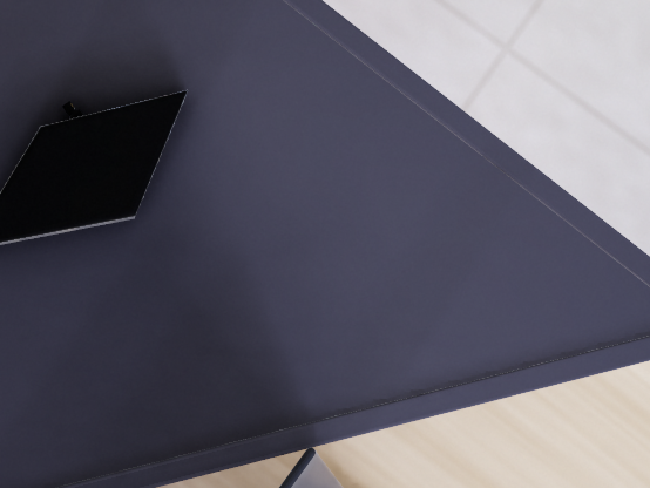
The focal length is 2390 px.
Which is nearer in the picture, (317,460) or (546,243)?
(317,460)

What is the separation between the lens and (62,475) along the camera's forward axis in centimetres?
153.7

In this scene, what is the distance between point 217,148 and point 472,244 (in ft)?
0.588

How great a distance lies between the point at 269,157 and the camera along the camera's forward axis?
156.7cm

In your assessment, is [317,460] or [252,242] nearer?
[317,460]

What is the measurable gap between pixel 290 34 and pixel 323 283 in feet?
0.541

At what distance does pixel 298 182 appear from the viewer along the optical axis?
5.143 ft

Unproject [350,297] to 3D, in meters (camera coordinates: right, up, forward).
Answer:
(0.016, -0.035, 1.566)

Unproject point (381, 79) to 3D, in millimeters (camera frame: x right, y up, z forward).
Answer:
(38, 109, 1579)

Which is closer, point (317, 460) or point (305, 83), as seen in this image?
point (317, 460)

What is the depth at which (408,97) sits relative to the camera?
1578 millimetres

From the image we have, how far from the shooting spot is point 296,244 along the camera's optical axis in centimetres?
156.5

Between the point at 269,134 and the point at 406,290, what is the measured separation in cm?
13.6

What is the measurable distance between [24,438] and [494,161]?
0.356m

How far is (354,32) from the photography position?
1.575 metres

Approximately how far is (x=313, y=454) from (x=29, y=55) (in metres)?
0.329

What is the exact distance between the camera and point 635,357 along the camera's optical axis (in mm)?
1582

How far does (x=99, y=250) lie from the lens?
1.550m

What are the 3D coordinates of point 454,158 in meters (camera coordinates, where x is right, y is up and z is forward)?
(0.086, 0.056, 1.581)

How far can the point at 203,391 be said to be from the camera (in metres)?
1.551

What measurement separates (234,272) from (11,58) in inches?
7.90
